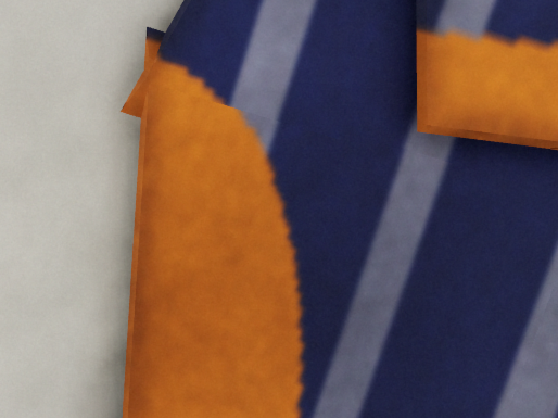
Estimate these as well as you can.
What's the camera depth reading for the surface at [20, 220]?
About 16.4 cm.
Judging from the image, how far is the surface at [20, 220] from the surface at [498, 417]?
Close to 8.0 cm.
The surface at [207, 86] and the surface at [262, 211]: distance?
My estimate is 2.1 cm.
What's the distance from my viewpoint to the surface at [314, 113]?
I'd say 15.6 cm.
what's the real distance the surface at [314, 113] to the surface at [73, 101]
Just about 3.8 cm.
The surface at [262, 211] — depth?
About 15.8 cm.
